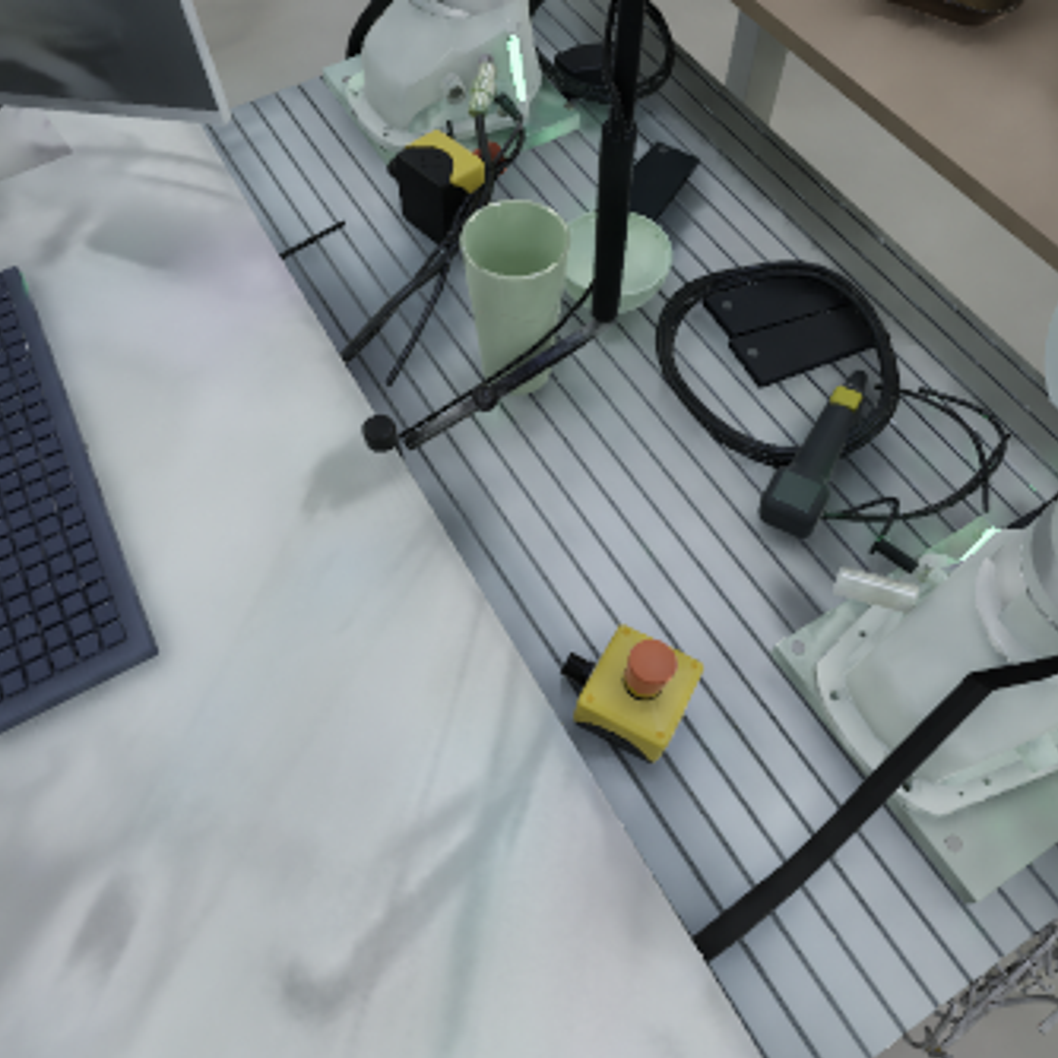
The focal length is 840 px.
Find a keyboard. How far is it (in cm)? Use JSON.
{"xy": [58, 584], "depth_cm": 63.4}
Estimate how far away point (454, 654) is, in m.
0.623
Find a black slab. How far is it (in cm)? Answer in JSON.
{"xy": [844, 331], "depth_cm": 81.6}
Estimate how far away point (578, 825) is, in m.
0.567
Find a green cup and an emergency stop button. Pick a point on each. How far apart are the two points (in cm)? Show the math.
Green cup: pixel (527, 251), depth ≈ 72.7 cm
Emergency stop button: pixel (647, 704), depth ≈ 60.4 cm
Difference in the image plane ≈ 38.3 cm
Depth difference = 72.7 - 60.4 = 12.3 cm
Straight-line distance = √(difference in the image plane² + depth difference²) = √(38.3² + 12.3²) = 40.2 cm
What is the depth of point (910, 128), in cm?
72.5
